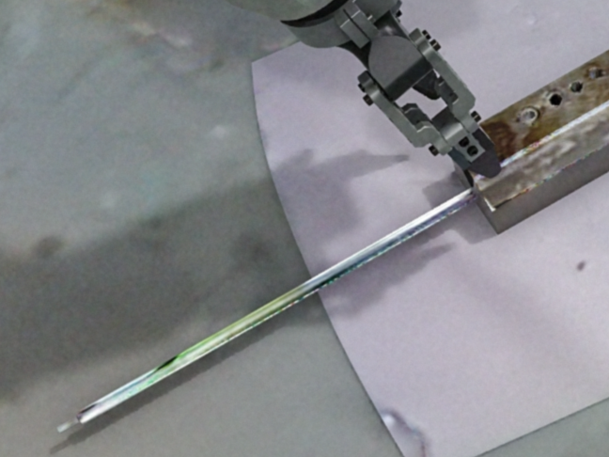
Q1. Can you tell me whether point (179, 43) or point (402, 88) is closer to the camera?
A1. point (402, 88)

Q2. From where this photo was taken, how far away is point (164, 178) in centimetres? Leave out the unit.
A2. 89.9

Q3. what is distance between point (164, 178) and point (179, 43)
[centimetres] Leave out the unit.
A3. 9.9

Q4. Tell me if point (200, 379) is beyond 140 cm from the camera.
A4. Nope.

